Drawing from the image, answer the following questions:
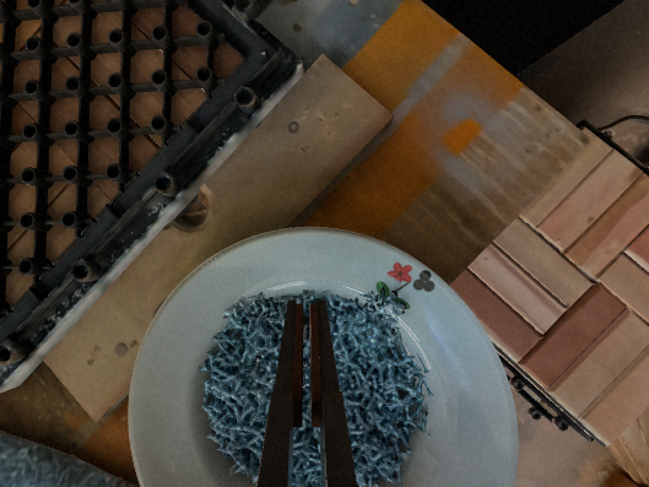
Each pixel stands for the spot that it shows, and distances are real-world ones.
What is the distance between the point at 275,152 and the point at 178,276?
0.350ft

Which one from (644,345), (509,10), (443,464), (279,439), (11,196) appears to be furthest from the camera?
(509,10)

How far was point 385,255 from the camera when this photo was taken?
0.584 feet

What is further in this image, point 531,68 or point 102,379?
point 531,68

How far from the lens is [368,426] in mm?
195

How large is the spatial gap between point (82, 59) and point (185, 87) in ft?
0.238

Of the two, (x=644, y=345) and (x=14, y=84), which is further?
(x=644, y=345)

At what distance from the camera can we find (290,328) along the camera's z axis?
0.403 feet

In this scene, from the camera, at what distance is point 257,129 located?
0.213m

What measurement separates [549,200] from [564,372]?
0.707ft

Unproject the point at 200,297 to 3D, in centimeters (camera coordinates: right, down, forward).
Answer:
(-7.5, 3.2, 18.5)

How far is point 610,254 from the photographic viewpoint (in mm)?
416

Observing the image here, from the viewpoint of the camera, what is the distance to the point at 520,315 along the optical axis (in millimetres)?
417

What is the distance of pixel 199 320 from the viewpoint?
0.187 metres

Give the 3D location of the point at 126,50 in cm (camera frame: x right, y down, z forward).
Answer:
(-13.0, -12.6, 20.1)

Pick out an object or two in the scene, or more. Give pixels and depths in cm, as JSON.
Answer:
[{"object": "white bowl", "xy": [482, 479], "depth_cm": 17.0}]

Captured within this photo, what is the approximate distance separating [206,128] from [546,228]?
1.392ft

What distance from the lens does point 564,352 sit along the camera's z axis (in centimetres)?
41.0
